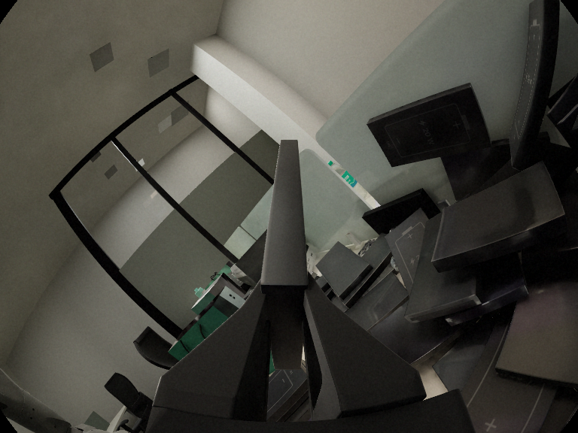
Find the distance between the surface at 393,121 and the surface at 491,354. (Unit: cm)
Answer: 34.2
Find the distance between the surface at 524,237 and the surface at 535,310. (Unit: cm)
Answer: 7.4
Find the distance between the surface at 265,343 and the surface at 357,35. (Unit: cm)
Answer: 202.4
